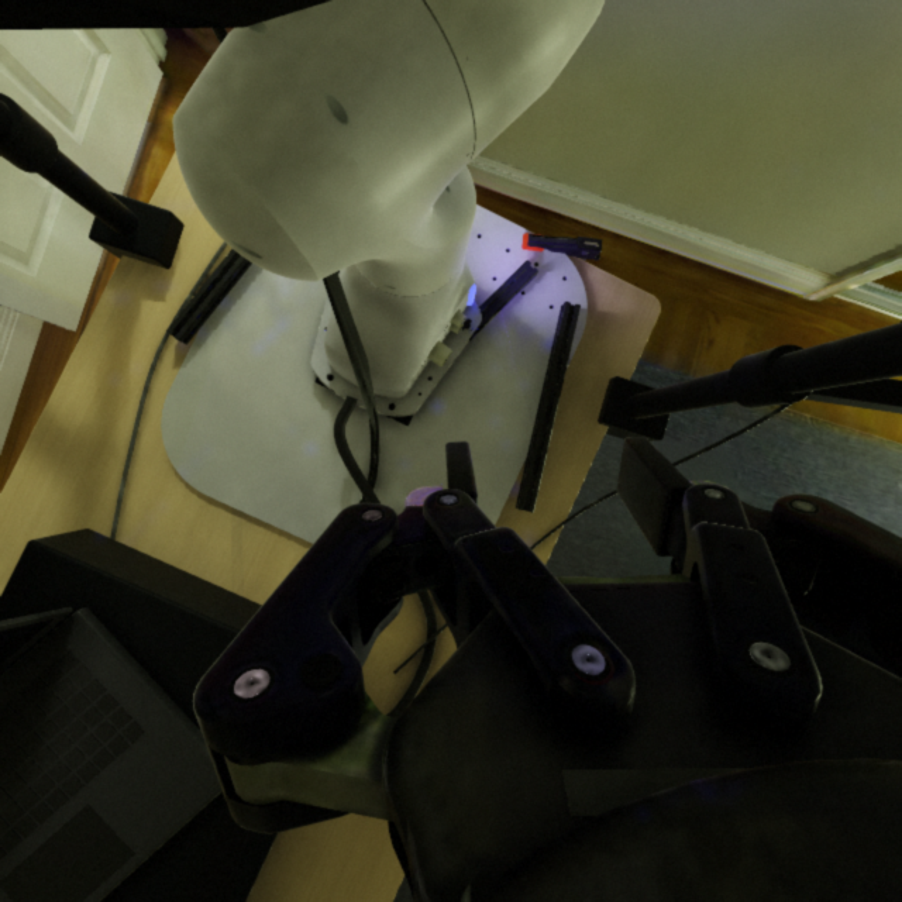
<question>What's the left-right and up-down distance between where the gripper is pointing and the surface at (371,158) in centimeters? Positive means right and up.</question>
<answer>-6.6, +10.4</answer>
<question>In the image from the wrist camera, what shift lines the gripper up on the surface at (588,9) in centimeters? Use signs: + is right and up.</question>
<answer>+4.1, +17.8</answer>
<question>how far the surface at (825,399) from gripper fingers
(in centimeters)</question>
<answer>33.8</answer>
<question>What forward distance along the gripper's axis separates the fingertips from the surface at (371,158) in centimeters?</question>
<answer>10.1</answer>
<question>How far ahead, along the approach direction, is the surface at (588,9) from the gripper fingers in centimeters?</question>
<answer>16.6</answer>
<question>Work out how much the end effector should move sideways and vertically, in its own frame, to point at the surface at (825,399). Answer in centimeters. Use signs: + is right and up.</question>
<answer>+26.3, -4.5</answer>
